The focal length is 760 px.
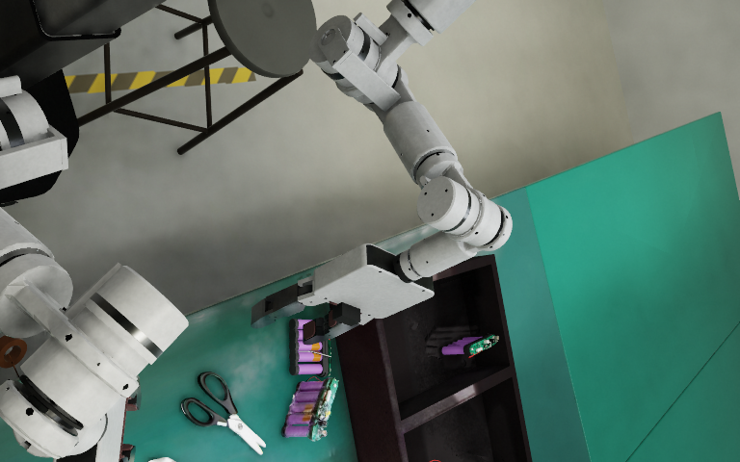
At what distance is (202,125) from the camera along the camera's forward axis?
7.558ft

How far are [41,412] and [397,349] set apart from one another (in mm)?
1173

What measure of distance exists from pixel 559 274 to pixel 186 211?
43.87 inches

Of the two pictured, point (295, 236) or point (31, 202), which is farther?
point (295, 236)

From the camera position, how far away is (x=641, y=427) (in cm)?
255.7

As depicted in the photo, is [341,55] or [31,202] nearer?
[341,55]

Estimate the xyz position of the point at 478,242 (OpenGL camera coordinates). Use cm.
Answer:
(14.5, -1.5, -102.2)

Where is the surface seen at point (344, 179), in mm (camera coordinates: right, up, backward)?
(-92, 186, -2747)

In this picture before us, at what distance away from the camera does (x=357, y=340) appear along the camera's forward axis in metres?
1.491

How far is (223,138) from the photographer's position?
7.728ft

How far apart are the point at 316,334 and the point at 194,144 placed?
1025 mm

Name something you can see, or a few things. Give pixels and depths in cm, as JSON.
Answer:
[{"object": "purple battery pack", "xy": [321, 397], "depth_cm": 137.0}, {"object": "black-handled scissors", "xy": [253, 438], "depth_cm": 134.1}]

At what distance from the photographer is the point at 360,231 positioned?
2.776 m

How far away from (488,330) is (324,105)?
1.218 m

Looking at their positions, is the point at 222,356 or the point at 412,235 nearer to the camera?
the point at 222,356

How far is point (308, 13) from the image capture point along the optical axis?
1824mm

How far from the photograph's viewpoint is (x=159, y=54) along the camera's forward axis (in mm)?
2221

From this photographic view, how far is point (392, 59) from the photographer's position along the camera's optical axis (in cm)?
116.2
